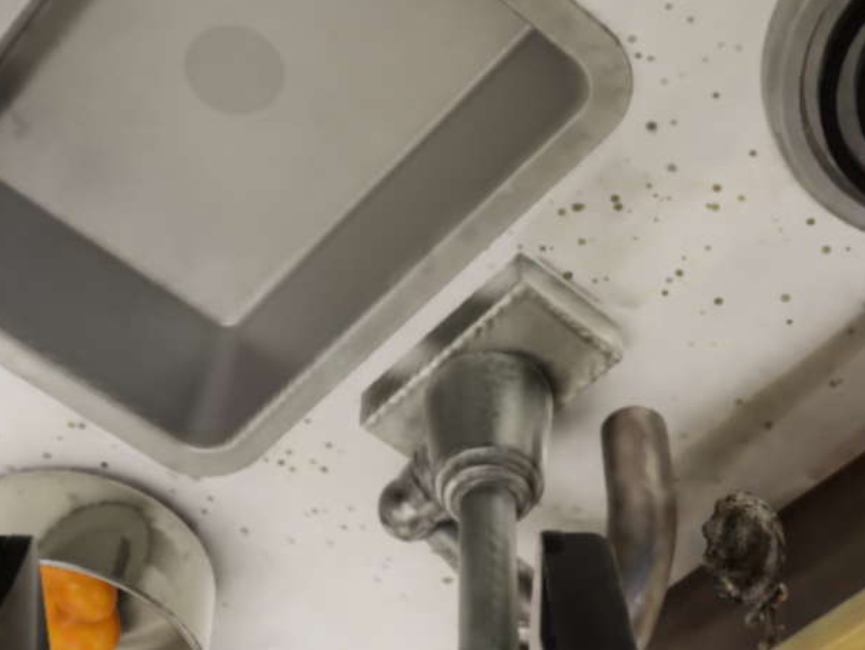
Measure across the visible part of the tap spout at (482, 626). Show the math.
Physical size ≈ 1.9 cm
Edges: (458, 628), (518, 624)
Size in the image = √((518 - 458)² + (628 - 624)²) = 60 px
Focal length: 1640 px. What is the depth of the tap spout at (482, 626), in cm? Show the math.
Distance from the camera = focal length · physical size / size in the image = 1640 · 1.9 / 60 = 51.9 cm
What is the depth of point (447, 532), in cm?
60.2
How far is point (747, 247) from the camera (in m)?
0.575
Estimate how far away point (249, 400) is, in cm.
64.4
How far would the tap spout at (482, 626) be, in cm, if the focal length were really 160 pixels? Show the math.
Distance from the camera = focal length · physical size / size in the image = 160 · 1.9 / 60 = 5.1 cm
